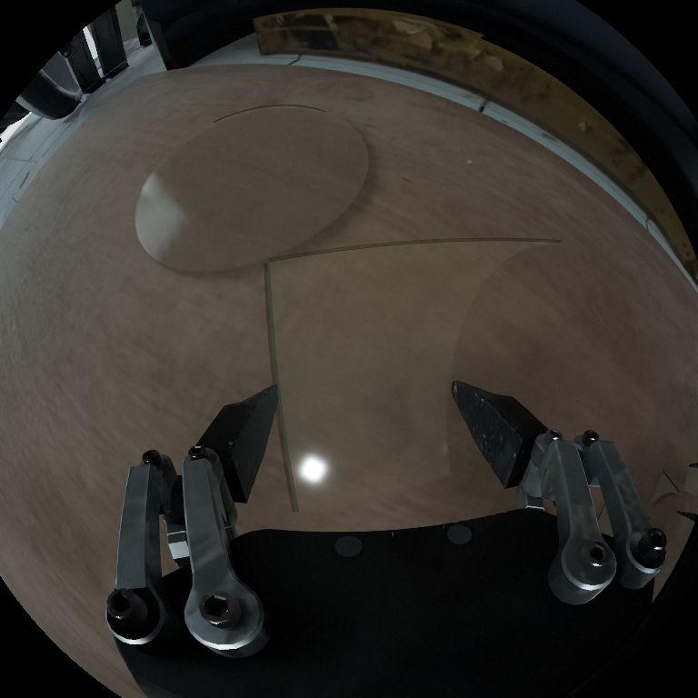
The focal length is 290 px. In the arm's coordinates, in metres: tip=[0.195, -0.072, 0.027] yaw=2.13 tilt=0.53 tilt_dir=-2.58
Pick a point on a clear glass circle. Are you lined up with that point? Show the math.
Clear glass circle: at (194, 199)
Spot straight below the gripper: (362, 390)
Gap right in the image ≈ -0.135 m
Gap up in the image ≈ 0.157 m
Image right, in the arm's axes = (cos(yaw), sin(yaw)) = (cos(2.13), sin(2.13)) = (-0.531, 0.848)
Image up, in the arm's axes = (-sin(yaw), cos(yaw)) = (-0.848, -0.531)
Move = gap right · image right + gap up · image up = -0.135 · (-0.531, 0.848) + 0.157 · (-0.848, -0.531) = (-0.061, -0.198) m
New position = tip + move = (0.195, -0.072) + (-0.061, -0.198) = (0.134, -0.270) m
Length of the move = √((-0.061)² + (-0.198)²) = 0.207 m
Lined up (within 0.02 m)? 0.207 ≥ 0.02, so no
